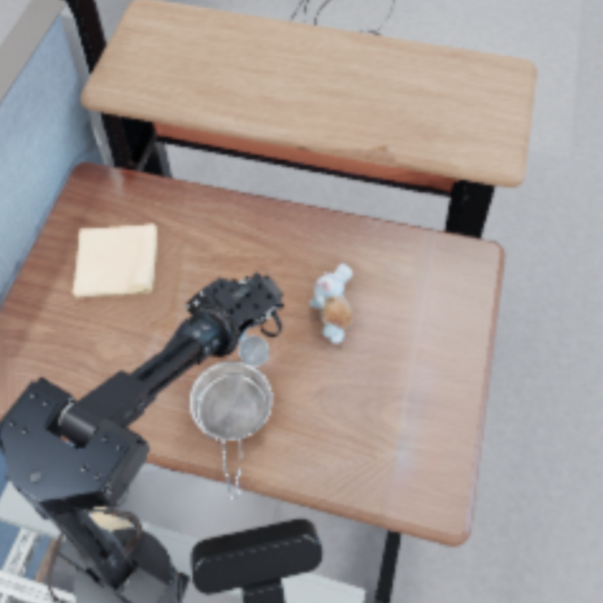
The distance between the lens and the silver pot at pixel (226, 388) is 1.085 metres.
For the yellow cloth at pixel (127, 257) versus the spot at pixel (391, 556), closer to the camera is the yellow cloth at pixel (127, 257).
The distance from the camera to the spot at pixel (545, 381) is 1.771 metres.
Looking at the spot at pixel (158, 183) and the spot at pixel (540, 312), what sits nearer the lens is the spot at pixel (158, 183).
The distance from the camera to the spot at pixel (112, 252) is 1.174 metres.
The camera sees the spot at pixel (297, 328) at a depth of 1.125 metres.
The spot at pixel (464, 376) sits 1.092 metres from the camera.
